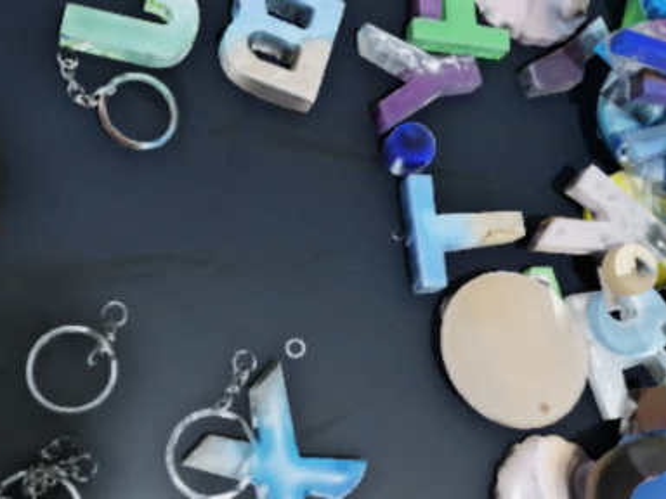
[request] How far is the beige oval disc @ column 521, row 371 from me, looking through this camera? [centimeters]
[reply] 30.8 cm.
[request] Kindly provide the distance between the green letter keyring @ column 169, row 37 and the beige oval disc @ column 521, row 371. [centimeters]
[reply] 17.2 cm.
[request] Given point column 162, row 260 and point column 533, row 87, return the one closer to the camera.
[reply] Point column 162, row 260.
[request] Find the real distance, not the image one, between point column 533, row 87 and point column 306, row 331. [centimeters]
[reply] 13.9 cm.
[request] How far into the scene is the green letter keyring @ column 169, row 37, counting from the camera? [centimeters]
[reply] 29.7 cm.
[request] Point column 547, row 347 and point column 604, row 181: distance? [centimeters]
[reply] 7.1 cm.
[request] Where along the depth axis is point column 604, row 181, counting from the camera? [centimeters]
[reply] 33.5 cm.
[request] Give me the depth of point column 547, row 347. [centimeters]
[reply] 31.4 cm.
